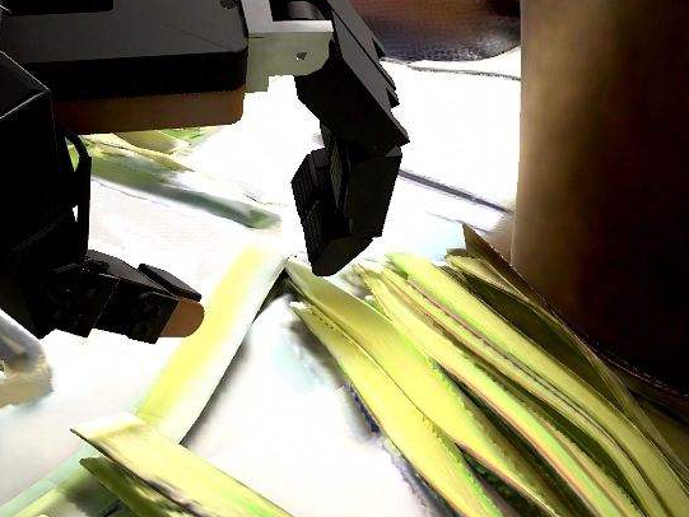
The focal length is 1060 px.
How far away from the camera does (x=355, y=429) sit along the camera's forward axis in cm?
52.8

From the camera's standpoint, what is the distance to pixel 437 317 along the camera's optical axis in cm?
61.4

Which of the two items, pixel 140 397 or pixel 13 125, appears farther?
pixel 140 397

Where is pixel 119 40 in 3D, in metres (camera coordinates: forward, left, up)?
(0.332, 0.071, 0.069)

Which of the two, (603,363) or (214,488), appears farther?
(603,363)

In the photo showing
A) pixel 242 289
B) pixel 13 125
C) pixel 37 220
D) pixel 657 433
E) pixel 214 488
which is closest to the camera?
pixel 13 125

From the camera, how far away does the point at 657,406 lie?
1.826ft

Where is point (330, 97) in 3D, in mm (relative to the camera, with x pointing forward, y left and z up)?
(369, 5, 56)

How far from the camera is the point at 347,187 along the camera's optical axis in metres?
0.414

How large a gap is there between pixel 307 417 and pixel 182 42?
0.251 m

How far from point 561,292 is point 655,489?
174 mm

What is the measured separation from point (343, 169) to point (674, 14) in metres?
0.228

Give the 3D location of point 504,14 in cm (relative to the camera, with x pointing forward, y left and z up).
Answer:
(113.5, -17.0, 25.9)

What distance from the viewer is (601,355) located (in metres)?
0.577

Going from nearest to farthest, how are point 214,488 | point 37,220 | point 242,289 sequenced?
1. point 37,220
2. point 214,488
3. point 242,289

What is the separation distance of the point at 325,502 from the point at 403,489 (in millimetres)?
37

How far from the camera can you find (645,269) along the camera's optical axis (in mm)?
561

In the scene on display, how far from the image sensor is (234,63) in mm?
339

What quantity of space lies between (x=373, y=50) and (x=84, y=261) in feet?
0.472

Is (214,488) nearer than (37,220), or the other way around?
(37,220)

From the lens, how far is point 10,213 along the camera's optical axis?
32.1 centimetres

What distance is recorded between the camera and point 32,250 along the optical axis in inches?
12.81

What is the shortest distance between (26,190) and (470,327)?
33.3 cm
